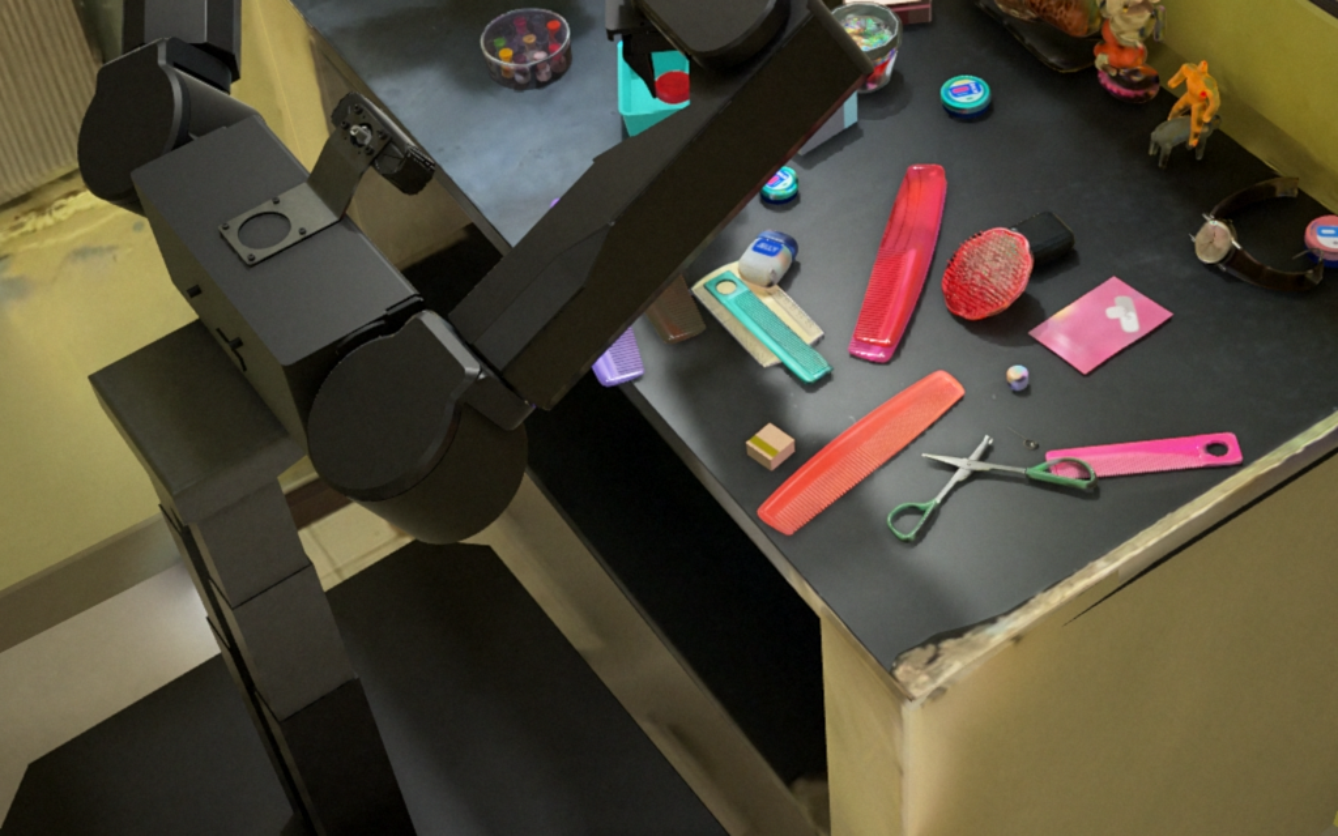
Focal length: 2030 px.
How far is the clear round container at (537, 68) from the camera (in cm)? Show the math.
Physical size ~ 7.7 cm
Edge pixels: (490, 76), (570, 64)
Apparent size = sqrt((570 - 490)**2 + (76 - 64)**2) = 81 px
Distance from the camera = focal length * physical size / apparent size = 2030 * 7.7 / 81 = 193.0 cm
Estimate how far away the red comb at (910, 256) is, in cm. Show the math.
Physical size ~ 4.4 cm
Edge pixels: (879, 247), (927, 262)
Apparent size = sqrt((927 - 879)**2 + (262 - 247)**2) = 50 px
Distance from the camera = focal length * physical size / apparent size = 2030 * 4.4 / 50 = 178.6 cm
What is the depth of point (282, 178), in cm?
154.0
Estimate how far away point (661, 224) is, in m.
1.38
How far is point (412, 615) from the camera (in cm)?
224.8
